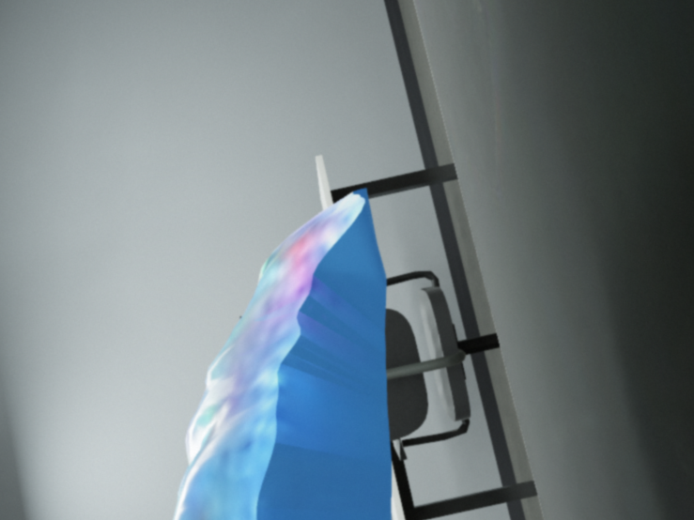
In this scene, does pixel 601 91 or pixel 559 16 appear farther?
pixel 559 16

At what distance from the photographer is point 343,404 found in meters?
0.190

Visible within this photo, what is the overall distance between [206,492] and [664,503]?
209 mm

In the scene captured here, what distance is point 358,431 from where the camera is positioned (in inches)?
7.33

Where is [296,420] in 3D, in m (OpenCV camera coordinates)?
(-0.009, 0.029, 0.179)

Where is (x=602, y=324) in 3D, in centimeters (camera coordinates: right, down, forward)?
(9.4, 2.4, 36.6)

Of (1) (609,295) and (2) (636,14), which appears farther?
(1) (609,295)

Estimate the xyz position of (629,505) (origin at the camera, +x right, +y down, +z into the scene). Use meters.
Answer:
(0.109, 0.095, 0.383)

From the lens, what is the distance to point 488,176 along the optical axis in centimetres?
51.7

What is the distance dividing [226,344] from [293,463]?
0.042 meters

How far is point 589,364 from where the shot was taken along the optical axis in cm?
39.7

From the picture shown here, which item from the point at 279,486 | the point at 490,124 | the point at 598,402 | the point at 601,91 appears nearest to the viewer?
the point at 279,486

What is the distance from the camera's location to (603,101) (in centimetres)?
31.2

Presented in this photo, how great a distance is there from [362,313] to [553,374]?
283mm

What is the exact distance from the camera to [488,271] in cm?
57.7

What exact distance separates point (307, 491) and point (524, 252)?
0.312 metres

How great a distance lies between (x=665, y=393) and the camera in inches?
12.32

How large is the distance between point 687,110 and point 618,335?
0.119 meters

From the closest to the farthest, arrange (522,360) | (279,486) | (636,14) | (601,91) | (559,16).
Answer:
1. (279,486)
2. (636,14)
3. (601,91)
4. (559,16)
5. (522,360)

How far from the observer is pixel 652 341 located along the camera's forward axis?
31.5 cm

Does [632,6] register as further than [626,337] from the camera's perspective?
No

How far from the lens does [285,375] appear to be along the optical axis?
0.187 m

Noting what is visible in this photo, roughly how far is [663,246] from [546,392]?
0.216 metres
